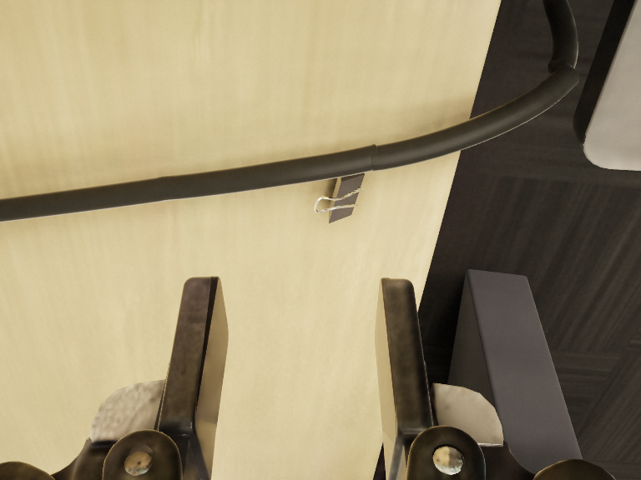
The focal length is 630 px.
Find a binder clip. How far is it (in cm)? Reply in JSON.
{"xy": [345, 197], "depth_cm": 22.0}
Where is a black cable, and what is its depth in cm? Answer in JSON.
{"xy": [431, 146], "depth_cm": 19.4}
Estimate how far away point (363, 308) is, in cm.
27.0
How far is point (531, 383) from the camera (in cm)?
116.6
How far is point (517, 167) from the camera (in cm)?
119.3
